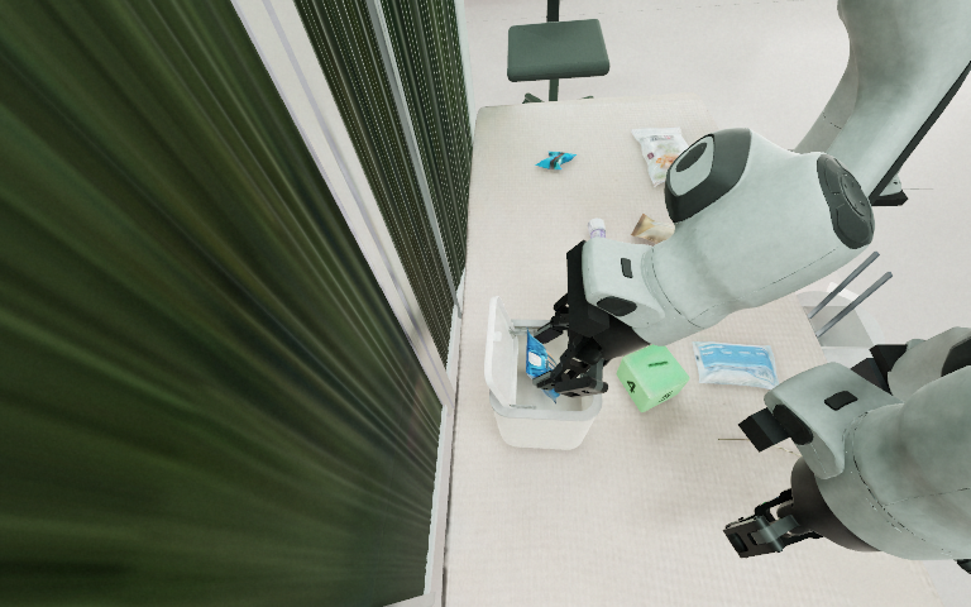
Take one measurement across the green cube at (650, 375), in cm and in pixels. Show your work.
Real size ≈ 9.1 cm
Opposite edges: (626, 390), (676, 359)
Apparent size = √((676 - 626)² + (390 - 359)²) = 59 px
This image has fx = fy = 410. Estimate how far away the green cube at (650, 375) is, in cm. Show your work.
Distance = focal length × real size / apparent size = 410 × 9.1 / 59 = 63.2 cm
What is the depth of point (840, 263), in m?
0.280
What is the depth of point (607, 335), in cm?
40.4
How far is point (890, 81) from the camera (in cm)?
35.9
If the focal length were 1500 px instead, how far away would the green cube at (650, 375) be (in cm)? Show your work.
Distance = focal length × real size / apparent size = 1500 × 9.1 / 59 = 231.4 cm
